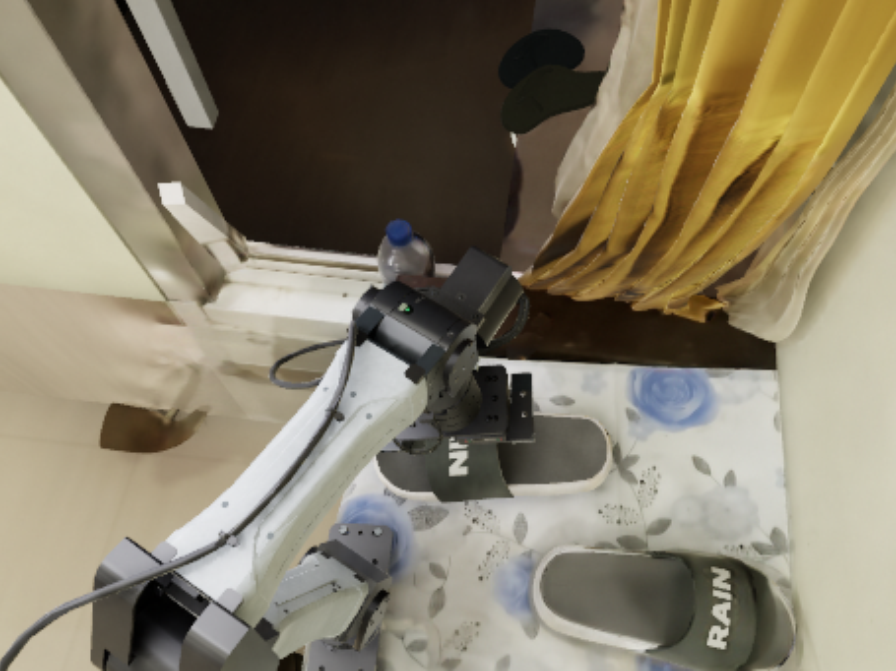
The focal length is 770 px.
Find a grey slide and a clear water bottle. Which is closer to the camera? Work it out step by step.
Grey slide: at (660, 599), depth: about 84.0 cm
Clear water bottle: at (408, 260), depth: about 104.6 cm
Depths: 84.0 < 104.6
Answer: grey slide
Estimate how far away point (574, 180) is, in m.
0.887
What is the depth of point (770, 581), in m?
0.852
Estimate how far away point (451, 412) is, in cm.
64.4
